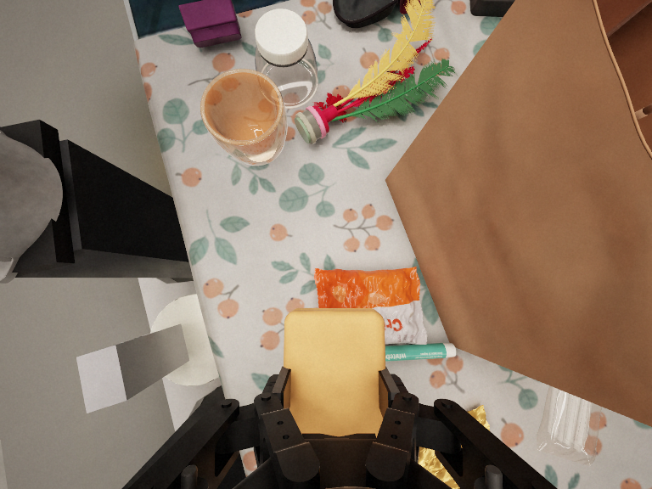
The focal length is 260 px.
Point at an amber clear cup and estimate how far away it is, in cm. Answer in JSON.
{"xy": [235, 118], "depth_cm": 29.9}
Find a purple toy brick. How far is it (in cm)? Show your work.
Position in the image: (214, 25)
Edge pixels: (186, 27), (236, 16)
Size in the image = √((236 - 186)² + (27 - 16)²) = 51 px
Physical size ≈ 6.1 cm
Depth = focal length × physical size / size in the image = 260 × 6.1 / 51 = 31.1 cm
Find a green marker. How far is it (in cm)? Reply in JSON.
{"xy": [450, 351], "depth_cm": 28.7}
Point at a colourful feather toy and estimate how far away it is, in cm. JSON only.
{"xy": [312, 115], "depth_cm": 29.6}
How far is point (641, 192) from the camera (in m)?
0.107
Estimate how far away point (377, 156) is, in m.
0.331
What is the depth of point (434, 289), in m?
0.298
